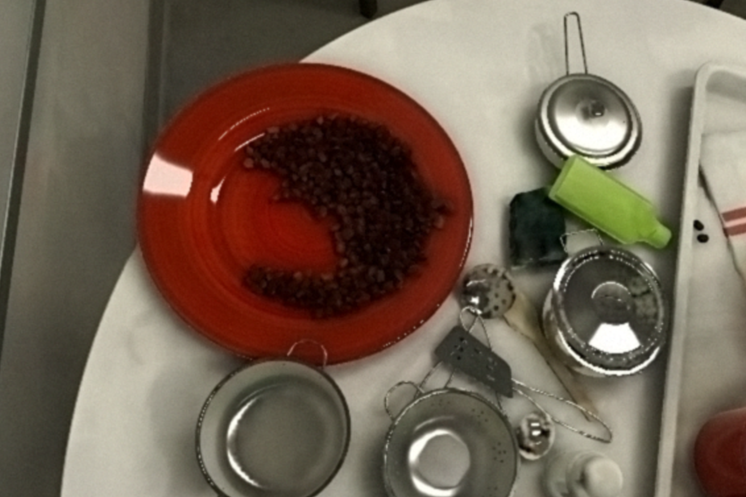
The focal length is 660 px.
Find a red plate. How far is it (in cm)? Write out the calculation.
Position in the image: (194, 231)
Edges: (137, 198), (473, 227)
Span in pixels = √((473 - 137)² + (227 - 198)²) = 337 px
True span ≈ 25.9 cm
Depth = focal length × true span / span in pixels = 660 × 25.9 / 337 = 50.7 cm
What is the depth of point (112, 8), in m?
1.040
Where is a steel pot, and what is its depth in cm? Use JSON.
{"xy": [287, 406], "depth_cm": 48.7}
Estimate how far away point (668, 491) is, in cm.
49.1
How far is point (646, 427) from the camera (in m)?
0.535
